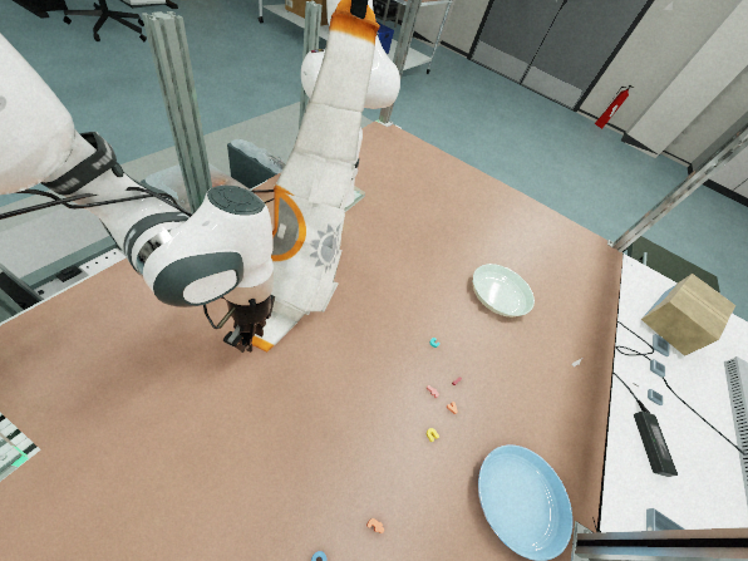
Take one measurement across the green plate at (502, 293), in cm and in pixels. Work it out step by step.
Physical size ~ 19.5 cm
Opposite edges: (478, 267), (525, 313)
Size in pixels = sqrt((525 - 478)**2 + (313 - 267)**2) = 66 px
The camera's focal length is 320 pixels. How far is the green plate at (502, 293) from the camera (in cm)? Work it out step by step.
Depth = focal length * physical size / size in pixels = 320 * 19.5 / 66 = 94.5 cm
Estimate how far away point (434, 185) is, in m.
1.284
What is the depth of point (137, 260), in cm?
39.5
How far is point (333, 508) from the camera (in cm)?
57.9
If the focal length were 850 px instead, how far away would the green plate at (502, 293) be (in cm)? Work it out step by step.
Depth = focal length * physical size / size in pixels = 850 * 19.5 / 66 = 251.1 cm
